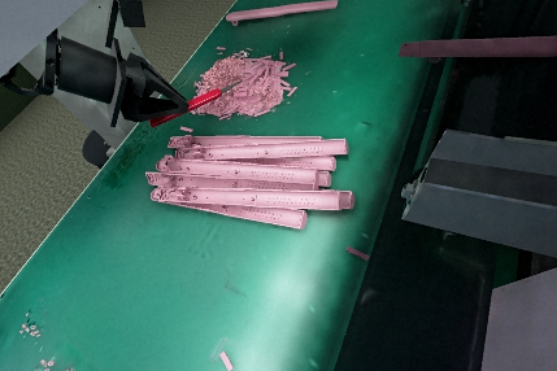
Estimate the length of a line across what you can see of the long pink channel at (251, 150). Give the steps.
Actual size ≈ 29.4 cm
Edge pixels: (175, 155), (347, 146)
Size in the image = √((347 − 175)² + (155 − 146)²) = 172 px
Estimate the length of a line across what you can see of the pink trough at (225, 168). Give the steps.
Actual size ≈ 27.6 cm
Edge pixels: (157, 162), (319, 177)
Size in the image = √((319 − 157)² + (177 − 162)²) = 163 px
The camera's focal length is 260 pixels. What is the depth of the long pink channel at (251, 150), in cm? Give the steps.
Depth = focal length × actual size ÷ size in the image = 260 × 29.4 ÷ 172 = 44.4 cm
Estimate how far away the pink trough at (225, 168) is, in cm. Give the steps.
Depth = focal length × actual size ÷ size in the image = 260 × 27.6 ÷ 163 = 44.0 cm
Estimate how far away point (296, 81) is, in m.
0.52
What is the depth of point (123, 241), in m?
0.43
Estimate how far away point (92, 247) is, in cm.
44.3
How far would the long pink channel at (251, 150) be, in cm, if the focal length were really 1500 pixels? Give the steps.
Depth = focal length × actual size ÷ size in the image = 1500 × 29.4 ÷ 172 = 256.4 cm
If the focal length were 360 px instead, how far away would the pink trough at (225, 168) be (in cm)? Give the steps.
Depth = focal length × actual size ÷ size in the image = 360 × 27.6 ÷ 163 = 61.0 cm
